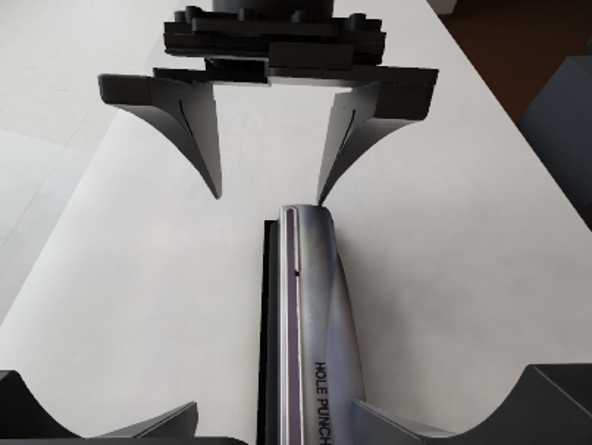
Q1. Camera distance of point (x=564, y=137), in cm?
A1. 33.7

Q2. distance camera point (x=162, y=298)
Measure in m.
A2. 0.210

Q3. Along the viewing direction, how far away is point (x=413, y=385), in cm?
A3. 18.7

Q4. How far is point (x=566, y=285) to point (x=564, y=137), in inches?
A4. 8.0

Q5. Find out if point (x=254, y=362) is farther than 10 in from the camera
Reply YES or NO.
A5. NO.

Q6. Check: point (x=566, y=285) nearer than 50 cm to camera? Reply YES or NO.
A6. YES.

